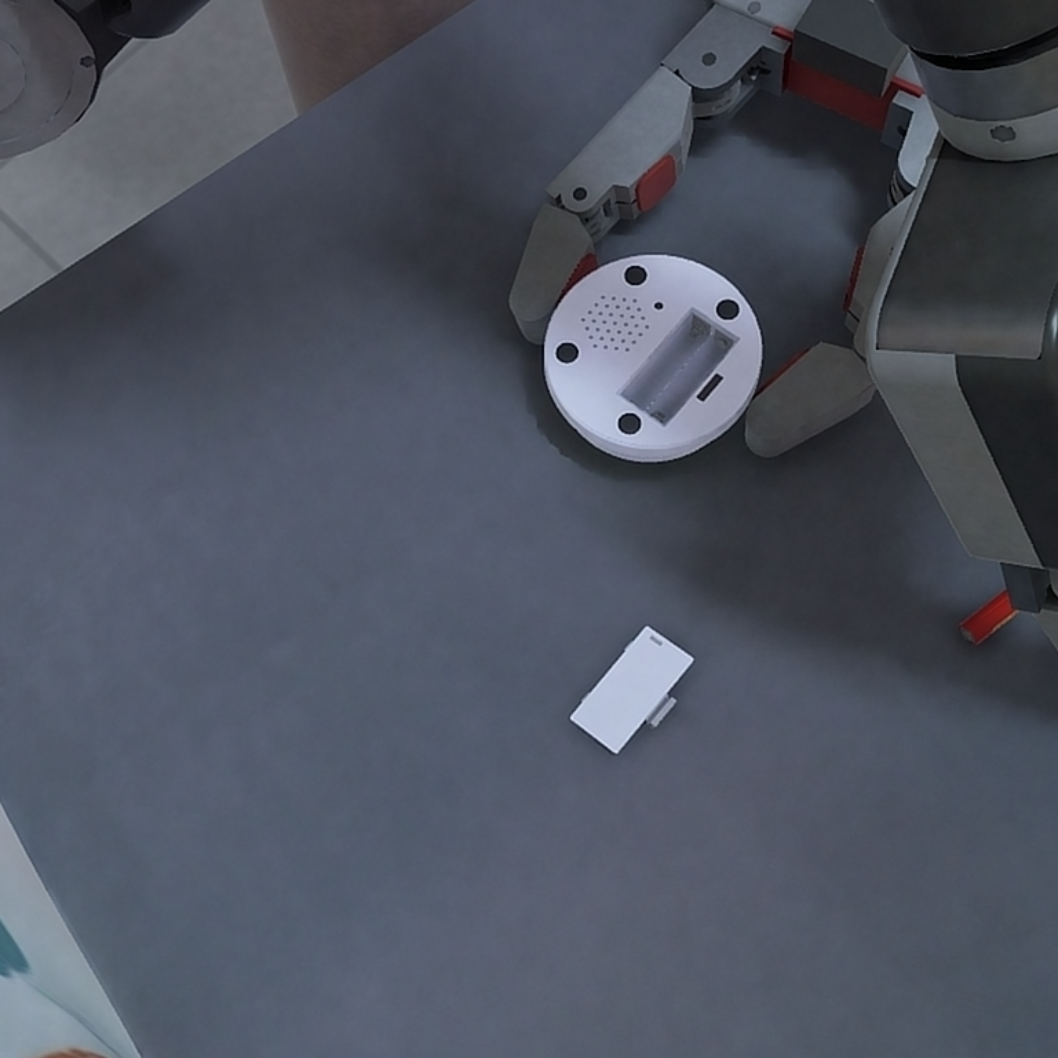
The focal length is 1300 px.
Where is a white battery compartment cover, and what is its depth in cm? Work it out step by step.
Position in the image: (653, 672)
Endpoints: (596, 739), (675, 646)
Span in pixels = √((675 - 596)² + (739 - 646)²) = 122 px
Actual span ≈ 5.0 cm
Distance from the camera = focal length · actual span / span in pixels = 1300 · 5.0 / 122 = 53.3 cm
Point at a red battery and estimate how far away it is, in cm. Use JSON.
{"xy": [996, 609], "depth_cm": 51.5}
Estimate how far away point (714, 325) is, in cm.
53.3
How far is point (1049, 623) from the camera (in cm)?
39.9
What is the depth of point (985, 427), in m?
0.292
